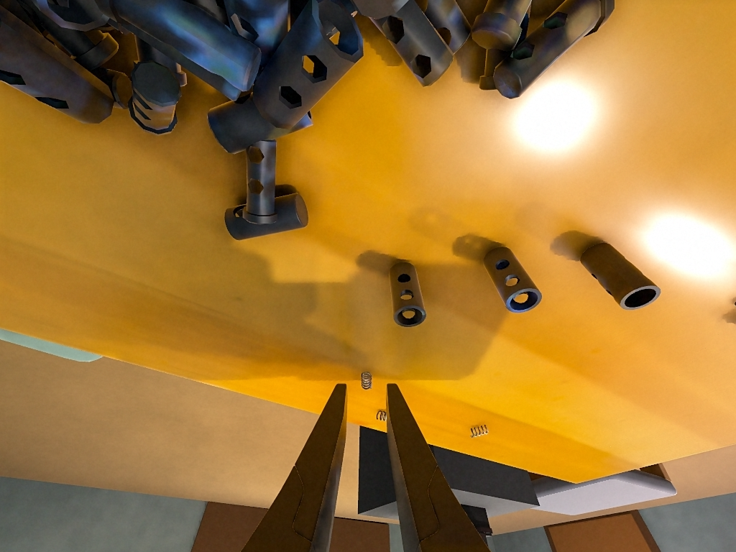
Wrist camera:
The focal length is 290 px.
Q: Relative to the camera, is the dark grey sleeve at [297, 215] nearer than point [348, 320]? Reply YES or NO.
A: YES
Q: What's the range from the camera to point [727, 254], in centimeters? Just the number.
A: 8.4
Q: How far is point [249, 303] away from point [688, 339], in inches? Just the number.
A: 6.5
